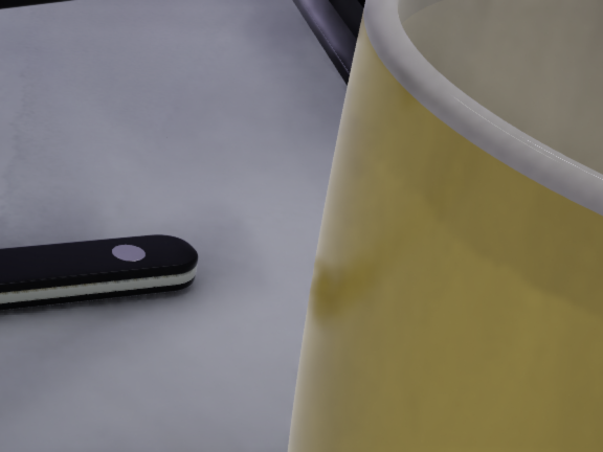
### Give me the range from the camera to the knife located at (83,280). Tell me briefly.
I'd say 25.3 cm.

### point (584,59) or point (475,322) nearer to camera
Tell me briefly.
Point (475,322) sits closer.

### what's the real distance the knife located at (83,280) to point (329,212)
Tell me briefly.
roughly 13.5 cm

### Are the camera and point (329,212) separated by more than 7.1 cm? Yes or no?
yes

